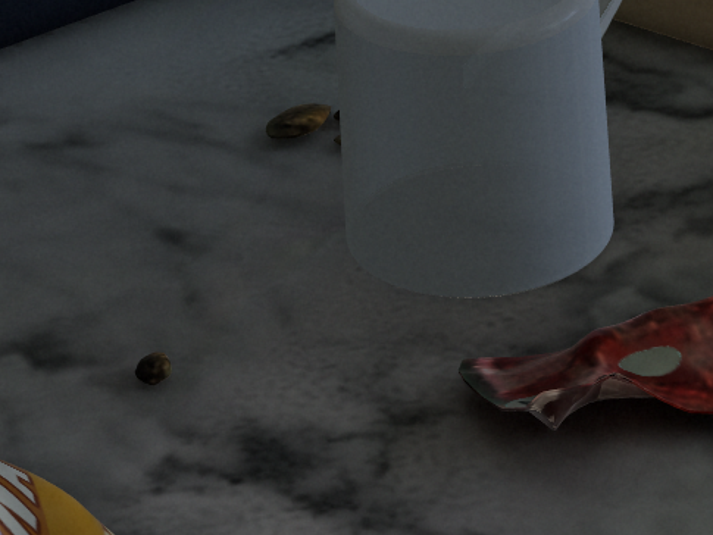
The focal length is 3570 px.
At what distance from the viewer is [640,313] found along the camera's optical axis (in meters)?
0.582

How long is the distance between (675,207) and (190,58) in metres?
0.109

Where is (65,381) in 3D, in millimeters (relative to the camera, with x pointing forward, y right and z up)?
(577, -47, -18)

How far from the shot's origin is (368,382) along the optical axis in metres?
0.570

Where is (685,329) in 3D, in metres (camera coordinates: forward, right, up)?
(0.555, 0.051, -0.010)

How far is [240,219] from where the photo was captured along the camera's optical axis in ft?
2.026

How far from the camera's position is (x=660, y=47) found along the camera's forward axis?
66.2cm

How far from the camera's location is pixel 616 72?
0.654 meters

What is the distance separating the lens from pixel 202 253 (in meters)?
0.609

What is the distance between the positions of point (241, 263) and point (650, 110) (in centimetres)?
8.5

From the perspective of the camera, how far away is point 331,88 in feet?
2.155

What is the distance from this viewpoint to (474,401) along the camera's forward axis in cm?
56.3
